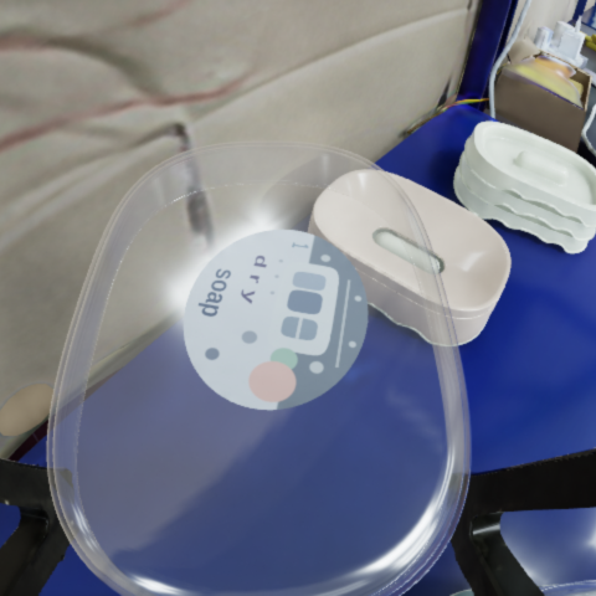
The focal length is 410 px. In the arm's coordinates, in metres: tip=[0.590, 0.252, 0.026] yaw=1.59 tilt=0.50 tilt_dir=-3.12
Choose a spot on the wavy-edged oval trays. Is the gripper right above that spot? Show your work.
Wavy-edged oval trays: pixel (530, 176)
Spot straight below the gripper: (268, 531)
Error right in the image: about 0.207 m
Error up in the image: about 0.232 m
Image right, in the arm's axes = (cos(yaw), sin(yaw)) = (cos(1.59), sin(1.59)) = (-0.019, 1.000)
Image up, in the arm's axes = (-sin(yaw), cos(yaw)) = (-1.000, -0.019)
Move = error right * image right + error up * image up = 0.207 * (-0.019, 1.000) + 0.232 * (-1.000, -0.019) = (-0.236, 0.203) m
New position = tip + move = (0.590, 0.252) + (-0.236, 0.203) = (0.354, 0.455) m
Length of the move = sqrt((-0.236)^2 + 0.203^2) = 0.311 m
Lined up (within 0.02 m)? 0.311 >= 0.02, so no
